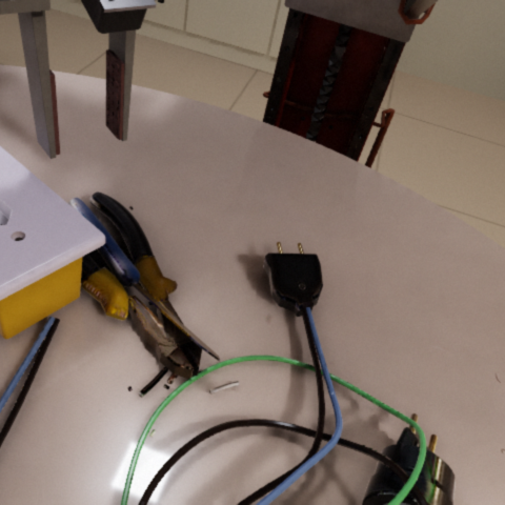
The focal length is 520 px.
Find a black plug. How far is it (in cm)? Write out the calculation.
Position in the image: (298, 277)
Opposite edges: (270, 284), (320, 270)
Size in the image = √((320 − 270)² + (284 − 270)²) = 52 px
True size ≈ 3.6 cm
Distance from the camera = focal length × true size / size in the image = 520 × 3.6 / 52 = 36.0 cm
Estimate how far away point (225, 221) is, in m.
0.420
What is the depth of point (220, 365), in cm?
31.9
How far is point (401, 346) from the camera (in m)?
0.359
